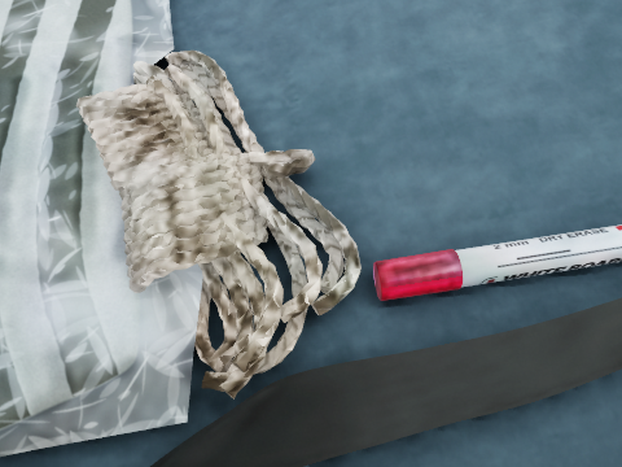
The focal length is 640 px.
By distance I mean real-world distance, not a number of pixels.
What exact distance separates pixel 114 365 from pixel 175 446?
0.037 m

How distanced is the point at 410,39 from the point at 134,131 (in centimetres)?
14.9

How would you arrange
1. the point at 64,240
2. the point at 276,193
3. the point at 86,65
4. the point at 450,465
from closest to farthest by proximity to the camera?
the point at 450,465, the point at 64,240, the point at 276,193, the point at 86,65

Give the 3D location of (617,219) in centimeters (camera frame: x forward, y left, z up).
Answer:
(27.0, -13.1, 0.6)

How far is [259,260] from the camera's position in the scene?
23.3 centimetres

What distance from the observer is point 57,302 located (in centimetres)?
23.6

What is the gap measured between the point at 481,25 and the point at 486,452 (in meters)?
0.211

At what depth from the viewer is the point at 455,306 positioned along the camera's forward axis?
25.2cm

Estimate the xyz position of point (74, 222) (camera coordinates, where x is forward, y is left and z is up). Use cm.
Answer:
(25.4, 9.3, 0.4)

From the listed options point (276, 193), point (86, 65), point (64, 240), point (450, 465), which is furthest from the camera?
point (86, 65)

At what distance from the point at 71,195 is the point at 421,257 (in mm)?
142

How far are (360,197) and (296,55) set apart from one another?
0.289 ft

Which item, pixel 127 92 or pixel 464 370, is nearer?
pixel 464 370

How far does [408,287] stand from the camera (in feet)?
0.797

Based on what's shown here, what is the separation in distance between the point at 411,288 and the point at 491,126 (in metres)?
0.098

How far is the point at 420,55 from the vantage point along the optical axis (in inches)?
12.43

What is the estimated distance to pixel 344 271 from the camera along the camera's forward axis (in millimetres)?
260

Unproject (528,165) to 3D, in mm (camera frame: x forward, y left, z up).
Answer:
(284, -97, 30)

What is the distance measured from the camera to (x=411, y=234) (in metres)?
0.268

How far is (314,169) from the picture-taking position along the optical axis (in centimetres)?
28.4

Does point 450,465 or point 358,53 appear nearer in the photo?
point 450,465

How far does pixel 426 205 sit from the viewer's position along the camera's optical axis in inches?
10.81

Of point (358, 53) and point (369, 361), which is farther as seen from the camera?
point (358, 53)
